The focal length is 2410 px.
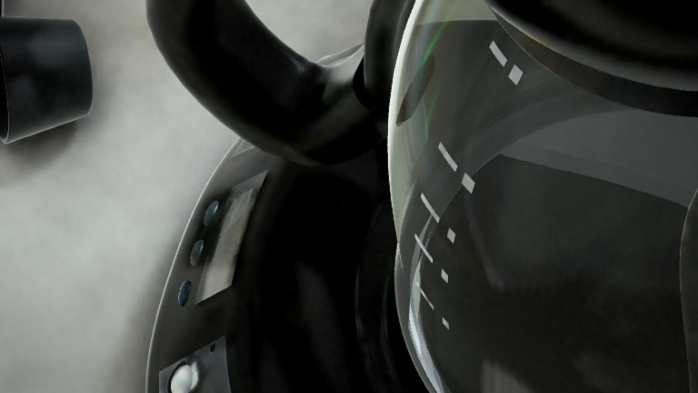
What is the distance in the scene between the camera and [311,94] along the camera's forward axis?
58.9cm

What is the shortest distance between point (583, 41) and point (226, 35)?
7.04 inches

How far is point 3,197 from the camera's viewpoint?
66.9 centimetres

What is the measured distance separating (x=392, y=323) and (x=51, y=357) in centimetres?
10.1

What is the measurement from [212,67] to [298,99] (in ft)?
0.080

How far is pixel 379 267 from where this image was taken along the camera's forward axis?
60.3cm

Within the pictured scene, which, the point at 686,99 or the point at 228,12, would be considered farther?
the point at 228,12

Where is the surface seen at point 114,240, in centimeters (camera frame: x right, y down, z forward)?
(-6.4, 1.2, 66.0)

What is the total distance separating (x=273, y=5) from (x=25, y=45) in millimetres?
83

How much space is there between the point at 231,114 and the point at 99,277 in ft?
0.287

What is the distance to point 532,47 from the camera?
0.470 metres

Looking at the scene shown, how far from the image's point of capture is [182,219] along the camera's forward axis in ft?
2.178

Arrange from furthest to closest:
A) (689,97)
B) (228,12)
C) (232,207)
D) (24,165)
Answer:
(24,165) > (232,207) > (228,12) > (689,97)

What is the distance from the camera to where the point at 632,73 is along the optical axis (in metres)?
0.423

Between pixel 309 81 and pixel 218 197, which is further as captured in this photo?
pixel 218 197

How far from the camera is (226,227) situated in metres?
0.618

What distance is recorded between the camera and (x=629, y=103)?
464 millimetres

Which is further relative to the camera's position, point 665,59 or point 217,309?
point 217,309

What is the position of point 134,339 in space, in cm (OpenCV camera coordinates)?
(-5.7, 3.8, 64.2)

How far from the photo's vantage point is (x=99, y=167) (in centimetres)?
67.4

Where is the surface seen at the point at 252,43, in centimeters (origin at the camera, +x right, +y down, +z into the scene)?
(-2.4, -3.7, 58.7)

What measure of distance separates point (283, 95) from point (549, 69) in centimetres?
13.2

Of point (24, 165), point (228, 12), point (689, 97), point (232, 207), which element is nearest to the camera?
point (689, 97)
